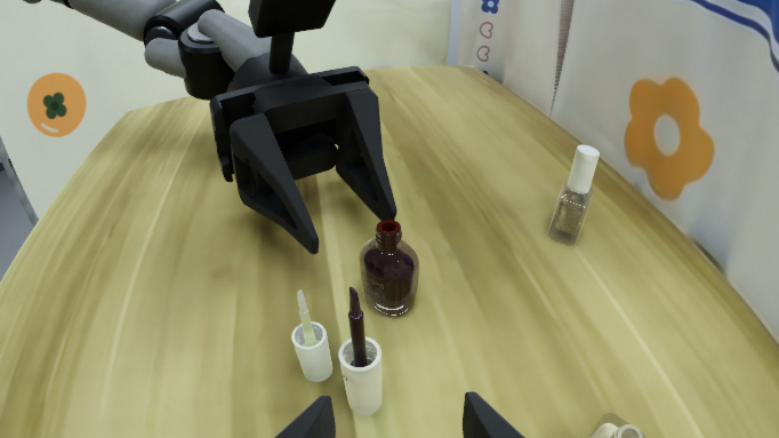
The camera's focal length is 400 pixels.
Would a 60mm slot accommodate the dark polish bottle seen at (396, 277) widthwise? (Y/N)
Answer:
Y
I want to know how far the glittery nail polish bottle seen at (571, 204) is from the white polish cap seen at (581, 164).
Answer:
around 28mm
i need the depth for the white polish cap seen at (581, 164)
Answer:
around 231mm
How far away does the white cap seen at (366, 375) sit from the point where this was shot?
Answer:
around 149mm
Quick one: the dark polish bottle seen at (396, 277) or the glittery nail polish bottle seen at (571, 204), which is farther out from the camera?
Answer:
the glittery nail polish bottle
